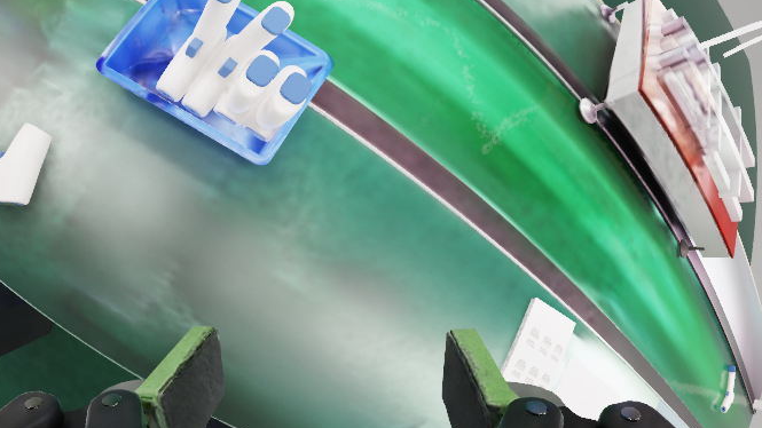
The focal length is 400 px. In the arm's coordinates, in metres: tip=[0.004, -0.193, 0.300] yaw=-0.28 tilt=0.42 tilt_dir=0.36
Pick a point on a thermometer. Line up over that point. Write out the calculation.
Thermometer: pixel (0, 175)
Going straight down, the gripper lands at: (252, 287)
Gap right in the image ≈ -0.277 m
Gap up in the image ≈ 0.117 m
Image right, in the arm's axes = (cos(yaw), sin(yaw)) = (cos(-0.28), sin(-0.28)) = (0.961, -0.276)
Image up, in the arm's axes = (-sin(yaw), cos(yaw)) = (0.276, 0.961)
Move = gap right × image right + gap up × image up = -0.277 × (0.961, -0.276) + 0.117 × (0.276, 0.961) = (-0.234, 0.189) m
Goal = tip + move = (0.004, -0.193) + (-0.234, 0.189) = (-0.230, -0.004) m
Length of the move = √((-0.234)² + 0.189²) = 0.301 m
Lined up to begin with (within 0.02 m)? 0.301 ≥ 0.02, so no
